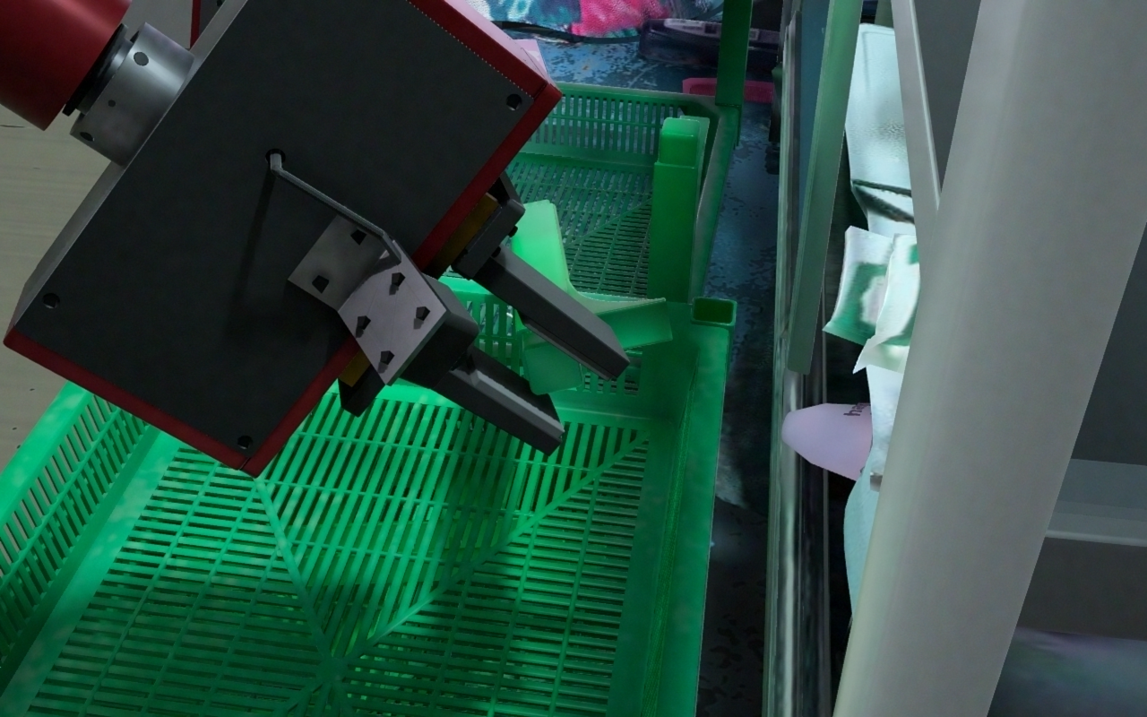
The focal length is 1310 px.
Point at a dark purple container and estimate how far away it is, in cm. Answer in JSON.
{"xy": [702, 46], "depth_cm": 120.5}
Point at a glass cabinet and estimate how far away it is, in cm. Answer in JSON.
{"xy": [814, 168], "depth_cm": 59.4}
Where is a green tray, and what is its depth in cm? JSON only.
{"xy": [721, 148], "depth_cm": 97.6}
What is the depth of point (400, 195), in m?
0.366
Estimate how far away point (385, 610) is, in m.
0.552
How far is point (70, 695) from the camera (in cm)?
51.5
